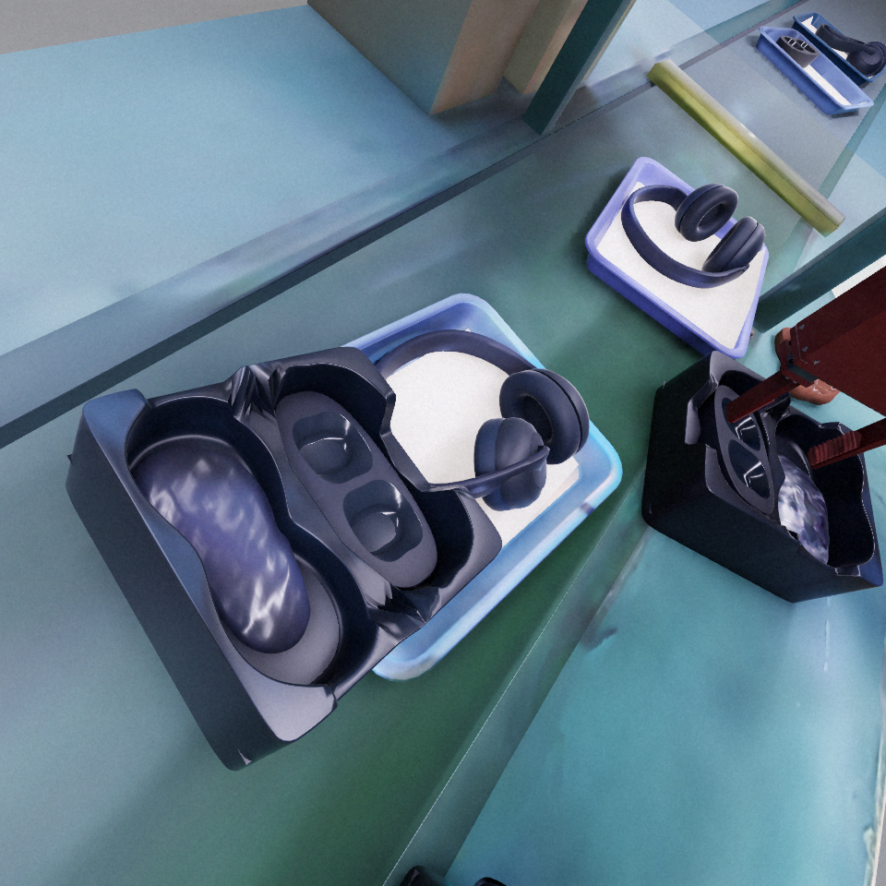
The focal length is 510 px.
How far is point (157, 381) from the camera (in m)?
0.427
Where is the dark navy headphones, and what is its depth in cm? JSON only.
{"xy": [545, 432], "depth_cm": 49.1}
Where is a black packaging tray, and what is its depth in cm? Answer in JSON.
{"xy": [692, 470], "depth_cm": 48.9}
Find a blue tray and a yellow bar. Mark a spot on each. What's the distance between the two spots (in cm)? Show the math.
Blue tray: at (822, 82), depth ~ 144.3 cm
Yellow bar: at (663, 70), depth ~ 103.4 cm
Difference across the image ~ 71.6 cm
Depth difference = 144.3 - 103.4 = 40.9 cm
Total distance = sqrt(difference across the image**2 + depth difference**2) = sqrt(71.6**2 + 40.9**2) = 82.5 cm
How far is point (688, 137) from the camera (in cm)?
99.4
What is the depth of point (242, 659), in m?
0.227
